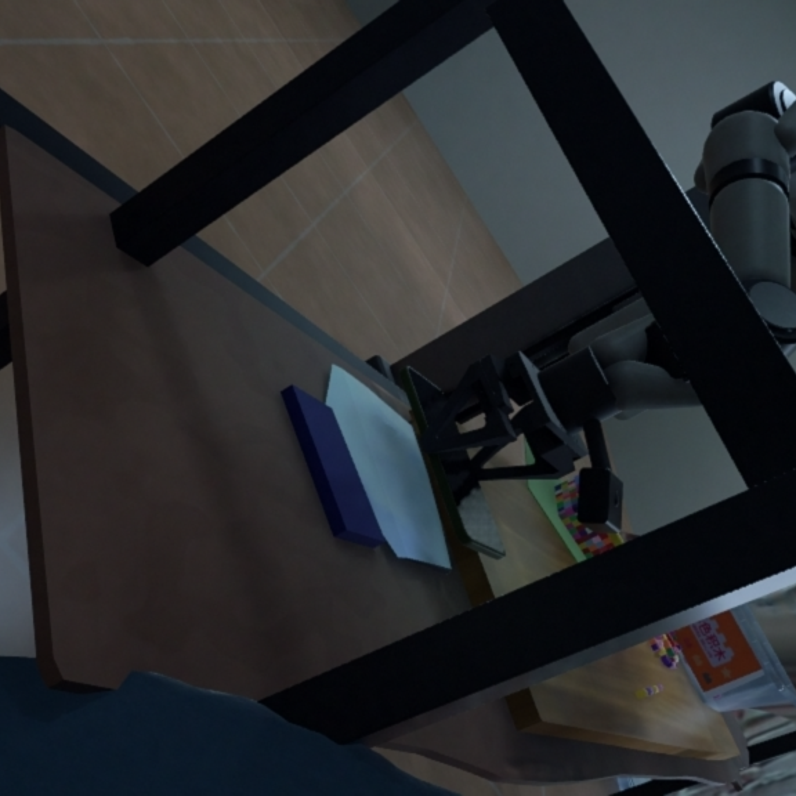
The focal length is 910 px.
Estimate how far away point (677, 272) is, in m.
0.360
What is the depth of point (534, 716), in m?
0.708
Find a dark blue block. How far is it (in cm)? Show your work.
Position in the image: (335, 499)
Endpoints: (299, 388), (362, 545)
Size in pixels = √((362 − 299)² + (545 − 388)²) = 169 px
Physical size ≈ 12.0 cm
Distance from the camera = focal length × physical size / size in pixels = 910 × 12.0 / 169 = 64.6 cm
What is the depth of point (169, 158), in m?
1.930
